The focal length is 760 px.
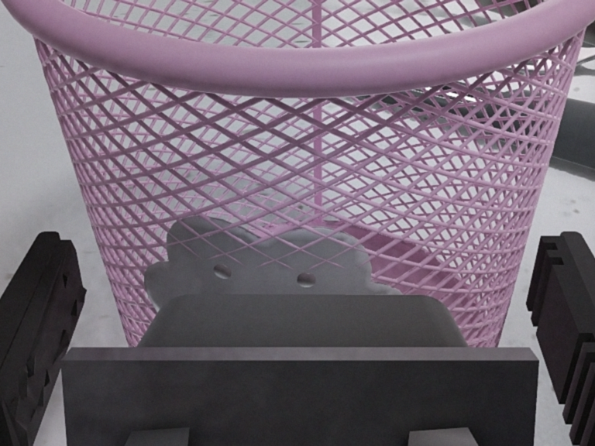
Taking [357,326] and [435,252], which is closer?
[357,326]

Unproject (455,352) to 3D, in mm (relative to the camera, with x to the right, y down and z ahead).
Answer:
(9, 8, 44)

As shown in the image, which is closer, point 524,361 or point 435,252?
point 524,361

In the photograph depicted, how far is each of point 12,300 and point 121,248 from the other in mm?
23

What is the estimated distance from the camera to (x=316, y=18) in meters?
0.160

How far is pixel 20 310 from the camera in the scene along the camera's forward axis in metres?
0.119

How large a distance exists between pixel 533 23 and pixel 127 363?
0.194ft

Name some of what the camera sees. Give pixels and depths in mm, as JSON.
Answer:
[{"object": "pink mesh utensil cup", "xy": [377, 252], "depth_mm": 98}]

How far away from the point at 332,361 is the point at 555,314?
9.1cm

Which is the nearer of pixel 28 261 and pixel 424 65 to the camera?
pixel 424 65

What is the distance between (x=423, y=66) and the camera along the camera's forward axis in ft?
0.253

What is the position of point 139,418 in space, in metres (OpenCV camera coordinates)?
(-0.009, 0.011, 0.044)

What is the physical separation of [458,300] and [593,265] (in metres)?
0.029

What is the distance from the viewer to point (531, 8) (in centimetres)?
8.3

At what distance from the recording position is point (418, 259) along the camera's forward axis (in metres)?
0.186

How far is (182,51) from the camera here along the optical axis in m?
0.078

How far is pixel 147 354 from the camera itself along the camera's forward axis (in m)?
0.044

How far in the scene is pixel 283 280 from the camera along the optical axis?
0.328 ft
